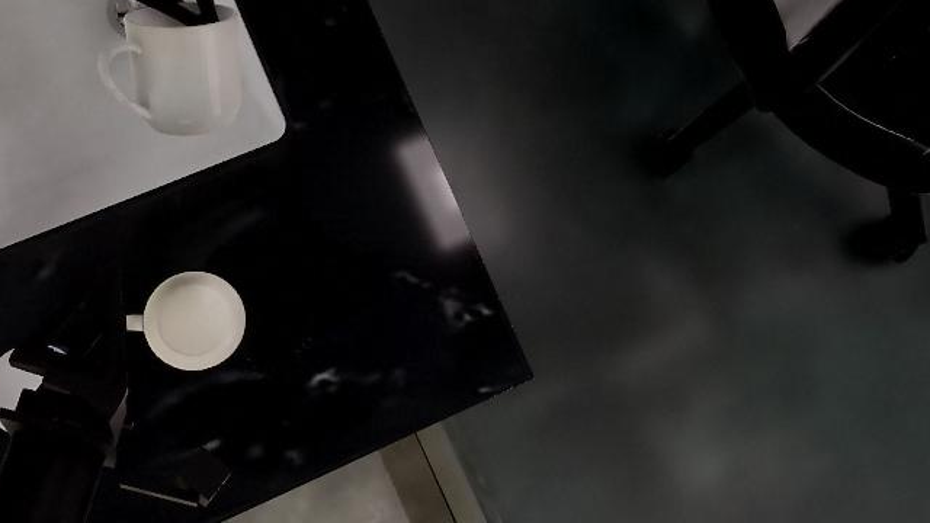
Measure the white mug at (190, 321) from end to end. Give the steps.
Physical size ≈ 7.9 cm
Opposite edges: (157, 355), (229, 284)
Size in pixels = √((229 - 157)² + (355 - 284)²) = 101 px
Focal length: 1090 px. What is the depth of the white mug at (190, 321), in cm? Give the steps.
Depth = focal length × physical size / size in pixels = 1090 × 7.9 / 101 = 85.3 cm
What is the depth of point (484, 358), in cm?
98.4
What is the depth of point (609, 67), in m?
1.62
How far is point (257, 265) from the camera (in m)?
0.97
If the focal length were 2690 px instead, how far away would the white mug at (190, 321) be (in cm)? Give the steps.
Depth = focal length × physical size / size in pixels = 2690 × 7.9 / 101 = 210.4 cm
